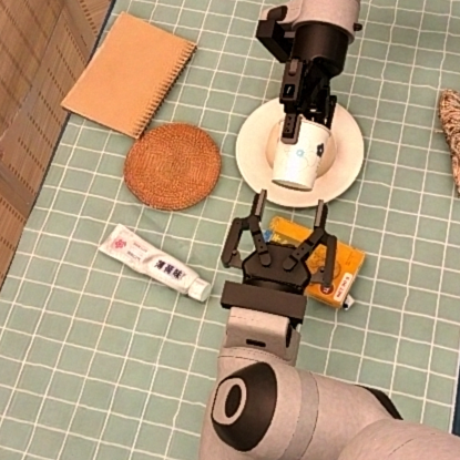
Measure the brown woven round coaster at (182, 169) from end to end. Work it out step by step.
True size ≈ 15.7 cm
Edges: (139, 200), (207, 133)
Size in pixels = √((207 − 139)² + (200 − 133)²) = 95 px
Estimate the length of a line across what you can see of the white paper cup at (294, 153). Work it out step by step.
True size ≈ 6.2 cm
Edges: (276, 147), (321, 162)
Size in pixels = √((321 − 276)² + (162 − 147)²) = 47 px
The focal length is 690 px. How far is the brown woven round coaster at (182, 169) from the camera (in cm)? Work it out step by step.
Distance = focal length × true size / size in pixels = 690 × 15.7 / 95 = 114.0 cm
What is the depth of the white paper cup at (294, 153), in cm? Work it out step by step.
Distance = focal length × true size / size in pixels = 690 × 6.2 / 47 = 91.0 cm
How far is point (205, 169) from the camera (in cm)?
110.9
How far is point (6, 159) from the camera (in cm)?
152.2
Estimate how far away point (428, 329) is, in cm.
99.9
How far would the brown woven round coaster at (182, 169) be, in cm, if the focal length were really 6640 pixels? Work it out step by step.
Distance = focal length × true size / size in pixels = 6640 × 15.7 / 95 = 1097.3 cm
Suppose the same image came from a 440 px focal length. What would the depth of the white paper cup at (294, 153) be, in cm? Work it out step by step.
Distance = focal length × true size / size in pixels = 440 × 6.2 / 47 = 58.0 cm
